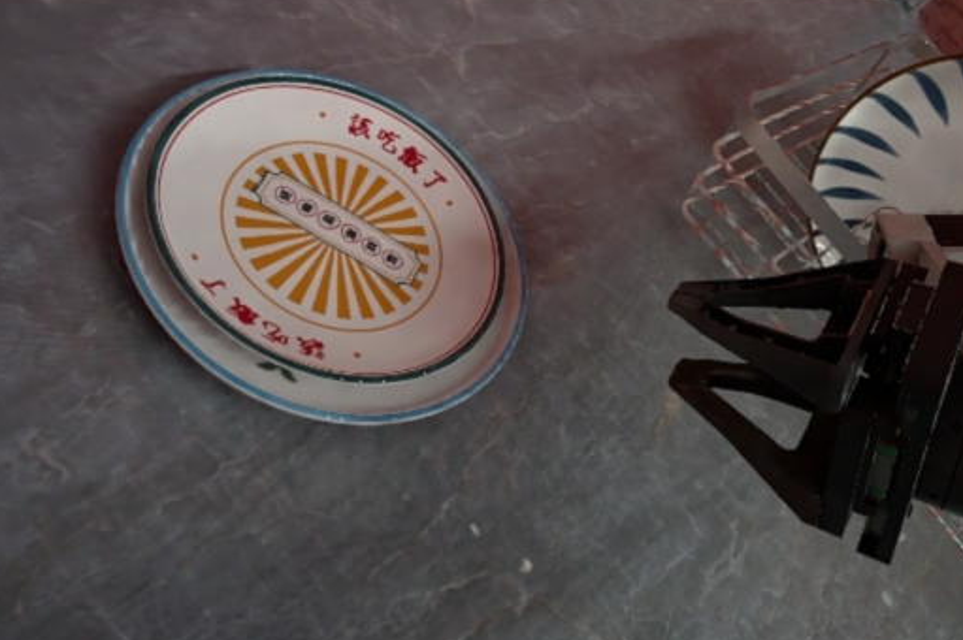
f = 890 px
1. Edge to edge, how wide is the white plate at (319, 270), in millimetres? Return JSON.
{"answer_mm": 178}
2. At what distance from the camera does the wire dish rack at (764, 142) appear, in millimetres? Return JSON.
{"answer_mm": 505}
